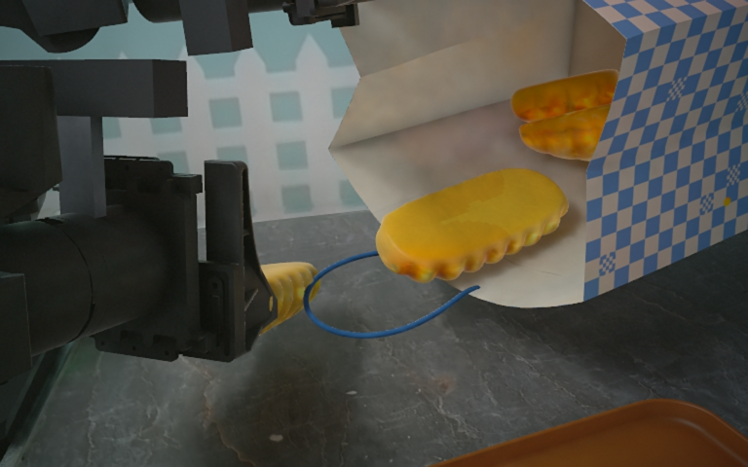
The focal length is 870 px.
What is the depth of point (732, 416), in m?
0.49
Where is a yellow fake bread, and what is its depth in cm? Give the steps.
Pixel: (528, 197)
Opposite edges: (457, 183), (486, 263)
Size in pixels = √((486 - 457)² + (263 - 183)²) = 85 px
Real size ≈ 6.0 cm
Distance = focal length · real size / size in pixels = 870 · 6.0 / 85 = 61.4 cm
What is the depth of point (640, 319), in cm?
60.0
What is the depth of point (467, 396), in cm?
53.5
